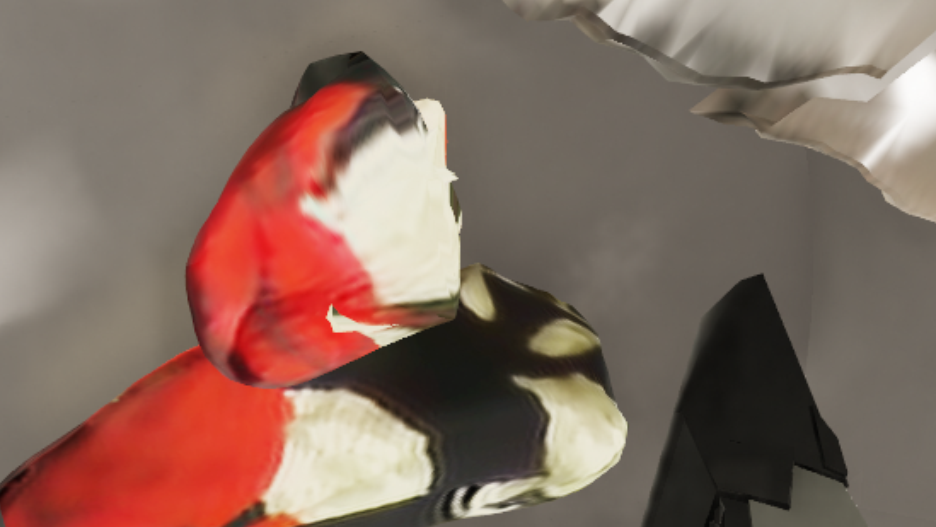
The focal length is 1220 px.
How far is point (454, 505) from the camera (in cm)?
18.1
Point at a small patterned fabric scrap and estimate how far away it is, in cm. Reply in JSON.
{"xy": [348, 229], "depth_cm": 15.2}
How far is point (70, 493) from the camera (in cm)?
17.9
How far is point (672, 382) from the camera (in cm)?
20.6
